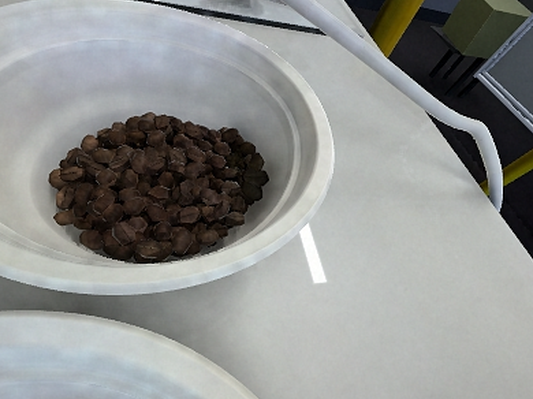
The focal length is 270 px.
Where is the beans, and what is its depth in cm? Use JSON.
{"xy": [215, 213], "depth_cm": 11.2}
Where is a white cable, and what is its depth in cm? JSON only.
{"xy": [306, 4], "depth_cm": 12.9}
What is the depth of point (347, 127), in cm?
21.2
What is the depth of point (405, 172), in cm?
19.8
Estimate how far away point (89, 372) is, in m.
0.06
